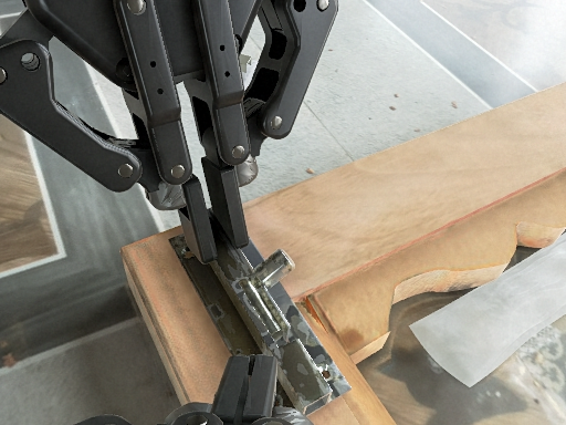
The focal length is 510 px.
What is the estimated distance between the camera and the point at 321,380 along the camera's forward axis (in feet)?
0.591

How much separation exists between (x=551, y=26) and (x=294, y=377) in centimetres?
43.4

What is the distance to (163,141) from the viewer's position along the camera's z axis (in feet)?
0.588

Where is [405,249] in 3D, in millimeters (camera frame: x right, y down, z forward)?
(58, 18, 243)

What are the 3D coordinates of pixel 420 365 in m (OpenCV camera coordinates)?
(0.063, 0.071, 0.234)

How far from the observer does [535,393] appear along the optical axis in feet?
0.755

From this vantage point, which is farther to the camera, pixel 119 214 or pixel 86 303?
pixel 119 214

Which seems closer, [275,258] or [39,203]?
[275,258]

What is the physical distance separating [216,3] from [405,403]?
0.178 m

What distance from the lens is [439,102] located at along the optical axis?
0.370 meters

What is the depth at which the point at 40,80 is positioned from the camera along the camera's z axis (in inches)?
6.03

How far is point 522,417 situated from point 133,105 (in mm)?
208

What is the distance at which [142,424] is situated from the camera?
20.7 centimetres

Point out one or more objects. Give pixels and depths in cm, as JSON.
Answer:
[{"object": "whitish plastic scrap", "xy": [472, 330], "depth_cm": 23.6}]

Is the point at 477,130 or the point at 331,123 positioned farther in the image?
the point at 331,123

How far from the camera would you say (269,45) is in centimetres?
20.9

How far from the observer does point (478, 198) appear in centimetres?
26.5

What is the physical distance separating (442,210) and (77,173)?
0.205 metres
